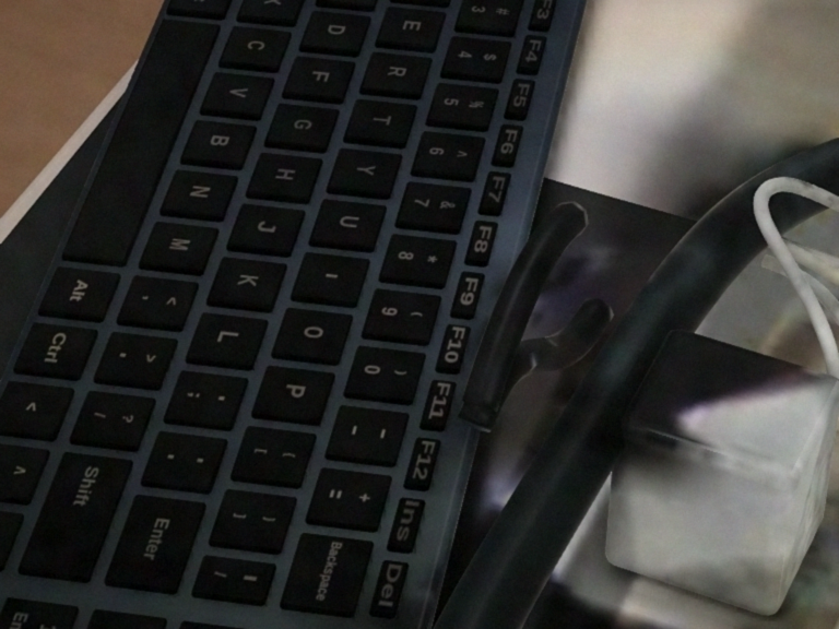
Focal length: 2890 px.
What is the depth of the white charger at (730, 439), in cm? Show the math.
Physical span ~ 5.2 cm
Edges: (685, 589), (757, 352)
Apparent span = sqrt((757 - 685)**2 + (589 - 352)**2) = 248 px
Distance from the camera = focal length * physical span / apparent span = 2890 * 5.2 / 248 = 60.6 cm
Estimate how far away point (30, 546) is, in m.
0.593
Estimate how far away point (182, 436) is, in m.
0.616
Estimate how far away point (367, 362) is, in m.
0.632
